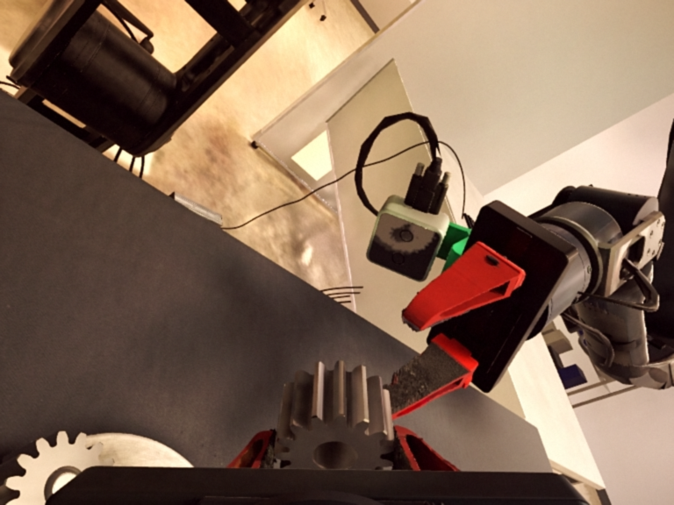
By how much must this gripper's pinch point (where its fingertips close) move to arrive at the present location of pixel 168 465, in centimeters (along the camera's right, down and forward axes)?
(-8.4, 4.0, 6.0)

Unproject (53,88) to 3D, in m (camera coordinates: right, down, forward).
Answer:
(-0.326, -0.189, 0.554)

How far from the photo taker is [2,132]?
264 millimetres

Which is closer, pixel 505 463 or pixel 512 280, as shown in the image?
pixel 512 280

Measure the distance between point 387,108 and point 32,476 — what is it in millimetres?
1923

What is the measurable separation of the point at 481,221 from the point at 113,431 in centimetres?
21.4

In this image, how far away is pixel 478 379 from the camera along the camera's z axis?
0.954 feet

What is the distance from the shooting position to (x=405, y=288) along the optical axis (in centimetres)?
151.5

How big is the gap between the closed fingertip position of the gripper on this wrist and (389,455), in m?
0.024

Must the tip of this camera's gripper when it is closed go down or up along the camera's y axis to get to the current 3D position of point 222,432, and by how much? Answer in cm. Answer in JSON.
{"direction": "down", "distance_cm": 4.1}

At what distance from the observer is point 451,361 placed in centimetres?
27.2

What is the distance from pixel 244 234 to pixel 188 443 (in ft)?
5.827

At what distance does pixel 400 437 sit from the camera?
0.167 meters

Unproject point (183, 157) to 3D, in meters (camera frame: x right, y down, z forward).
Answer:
(-0.608, -0.378, 1.917)

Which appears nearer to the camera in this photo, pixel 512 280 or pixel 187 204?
pixel 512 280

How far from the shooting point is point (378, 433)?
0.528ft

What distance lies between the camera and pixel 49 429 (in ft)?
0.704

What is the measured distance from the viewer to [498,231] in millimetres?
248

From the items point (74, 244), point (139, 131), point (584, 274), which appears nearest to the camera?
point (74, 244)

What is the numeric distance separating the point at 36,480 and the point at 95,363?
0.080 meters

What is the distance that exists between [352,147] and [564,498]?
200.9 centimetres

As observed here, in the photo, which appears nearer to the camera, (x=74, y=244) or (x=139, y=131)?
(x=74, y=244)

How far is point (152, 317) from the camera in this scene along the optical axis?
0.946 ft

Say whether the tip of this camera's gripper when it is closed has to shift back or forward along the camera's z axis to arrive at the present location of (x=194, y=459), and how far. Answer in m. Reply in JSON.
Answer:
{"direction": "forward", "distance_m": 0.083}

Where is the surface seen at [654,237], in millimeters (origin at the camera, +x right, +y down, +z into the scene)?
(224, -11, 340)

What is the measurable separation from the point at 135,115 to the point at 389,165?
1304mm

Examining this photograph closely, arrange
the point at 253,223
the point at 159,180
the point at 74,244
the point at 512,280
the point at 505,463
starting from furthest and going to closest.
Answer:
the point at 253,223, the point at 159,180, the point at 505,463, the point at 74,244, the point at 512,280
